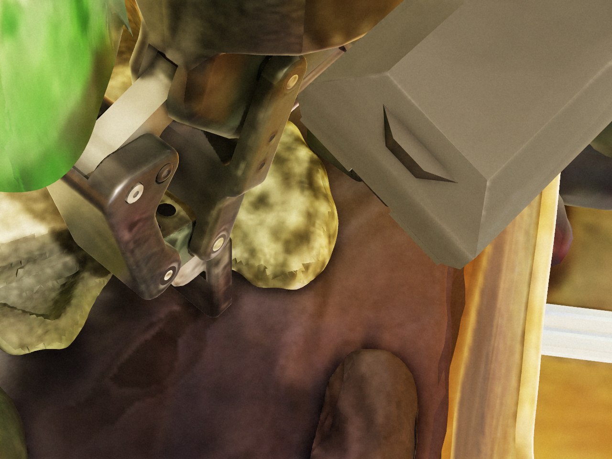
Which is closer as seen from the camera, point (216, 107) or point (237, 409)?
point (216, 107)

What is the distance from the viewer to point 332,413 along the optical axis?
18.97 inches

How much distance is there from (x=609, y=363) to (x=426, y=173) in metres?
1.78

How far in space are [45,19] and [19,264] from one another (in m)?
0.14

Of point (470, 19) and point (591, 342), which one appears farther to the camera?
point (591, 342)

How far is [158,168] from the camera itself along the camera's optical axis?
1.317 feet

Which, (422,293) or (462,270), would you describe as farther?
(462,270)

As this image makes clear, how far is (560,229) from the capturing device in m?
2.04

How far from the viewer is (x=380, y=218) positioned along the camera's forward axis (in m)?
0.53

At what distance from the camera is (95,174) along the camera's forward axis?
395mm

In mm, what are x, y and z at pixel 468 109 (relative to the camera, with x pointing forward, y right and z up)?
(313, 29, 21)

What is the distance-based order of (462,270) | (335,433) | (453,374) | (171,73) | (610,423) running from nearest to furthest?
(171,73), (335,433), (462,270), (453,374), (610,423)

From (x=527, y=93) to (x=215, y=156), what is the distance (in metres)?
0.14

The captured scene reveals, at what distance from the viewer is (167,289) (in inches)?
20.20

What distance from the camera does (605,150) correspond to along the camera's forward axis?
2106 mm

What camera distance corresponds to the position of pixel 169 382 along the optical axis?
49.8 centimetres

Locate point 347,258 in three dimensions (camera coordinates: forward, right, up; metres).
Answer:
(0.519, 0.012, -0.009)

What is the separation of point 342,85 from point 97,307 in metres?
0.21

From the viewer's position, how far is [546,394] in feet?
6.63

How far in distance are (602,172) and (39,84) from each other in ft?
6.03

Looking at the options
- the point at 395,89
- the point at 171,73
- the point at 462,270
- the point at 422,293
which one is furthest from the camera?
the point at 462,270

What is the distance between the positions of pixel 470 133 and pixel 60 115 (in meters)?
0.09

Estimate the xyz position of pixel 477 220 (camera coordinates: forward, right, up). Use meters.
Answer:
(0.313, 0.031, 0.002)
